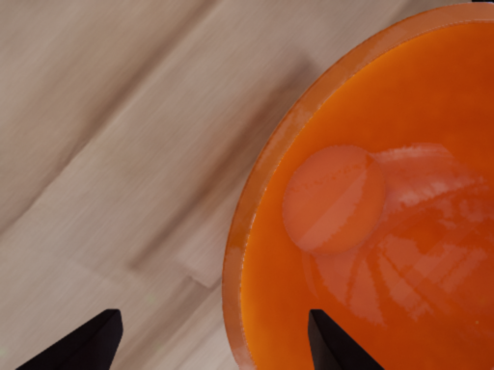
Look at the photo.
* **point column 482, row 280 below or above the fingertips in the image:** above
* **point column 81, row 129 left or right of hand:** left
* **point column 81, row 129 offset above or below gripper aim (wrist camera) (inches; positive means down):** -2.4
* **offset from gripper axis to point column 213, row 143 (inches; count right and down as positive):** [-0.5, -2.0]
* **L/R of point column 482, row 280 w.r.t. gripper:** right
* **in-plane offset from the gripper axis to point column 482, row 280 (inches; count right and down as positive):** [7.2, 1.9]
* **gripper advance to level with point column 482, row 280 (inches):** 3.5
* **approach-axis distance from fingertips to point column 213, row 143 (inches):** 4.3
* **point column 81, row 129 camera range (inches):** 6.1
